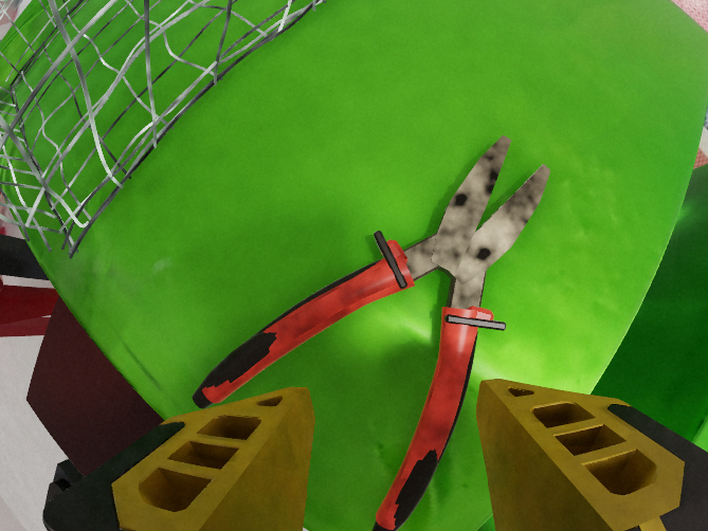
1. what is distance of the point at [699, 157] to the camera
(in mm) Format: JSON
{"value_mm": 334}
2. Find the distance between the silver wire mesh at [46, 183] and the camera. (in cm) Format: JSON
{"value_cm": 8.7}
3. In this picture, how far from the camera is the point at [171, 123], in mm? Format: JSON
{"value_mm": 155}
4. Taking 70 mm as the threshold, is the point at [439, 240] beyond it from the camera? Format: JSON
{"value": true}
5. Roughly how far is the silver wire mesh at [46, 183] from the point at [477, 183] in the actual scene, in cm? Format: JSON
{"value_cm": 15.7}
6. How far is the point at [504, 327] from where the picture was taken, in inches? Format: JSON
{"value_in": 4.7}
